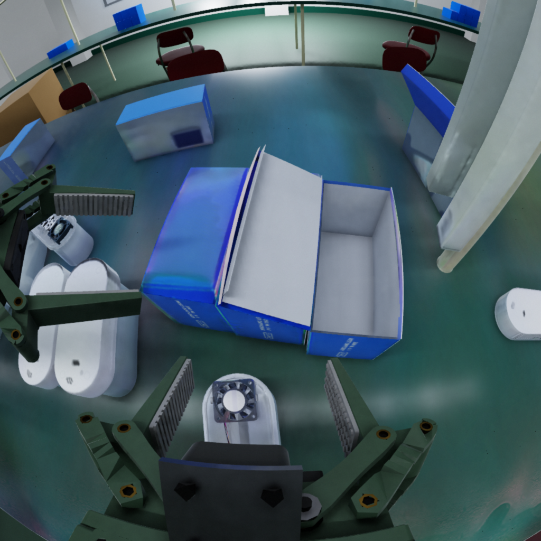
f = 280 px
Query: Give me the range from the camera to the surface at [19, 138].
Result: 52.0 cm
Query: How far is the folding carton at [172, 118] from the surface at [321, 406]?
Result: 51.9 cm
Query: Between the folding carton at [172, 118] and the surface at [208, 273], what's closest to the camera?
Result: The surface at [208, 273]
Query: In three-dimensional space, how far apart are the surface at [57, 451] and the surface at [162, 184]?
Result: 48.0 cm
Query: Along the viewing direction, how far away is the surface at [321, 406]?
Result: 28.7 cm
Query: What distance separates the surface at [266, 201] from the camera?
Result: 25.5 cm
Query: Depth estimate for the surface at [162, 184], please.
Result: 47.0 cm
